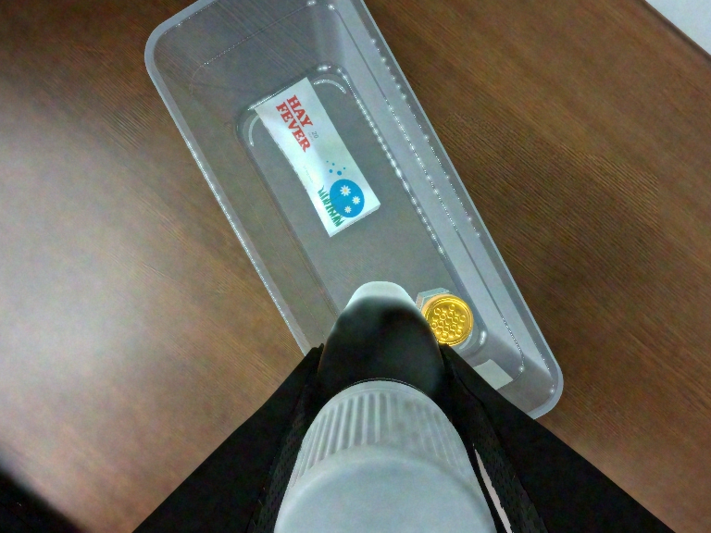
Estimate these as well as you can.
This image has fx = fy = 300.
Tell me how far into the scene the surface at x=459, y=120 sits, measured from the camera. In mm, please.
~273 millimeters
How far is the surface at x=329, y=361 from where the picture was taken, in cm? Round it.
~7 centimeters
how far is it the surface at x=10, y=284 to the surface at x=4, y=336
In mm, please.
~50 millimeters
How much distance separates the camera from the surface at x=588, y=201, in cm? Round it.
~27 centimeters
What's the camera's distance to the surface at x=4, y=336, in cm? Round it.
~31 centimeters
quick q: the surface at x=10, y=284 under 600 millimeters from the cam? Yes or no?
yes
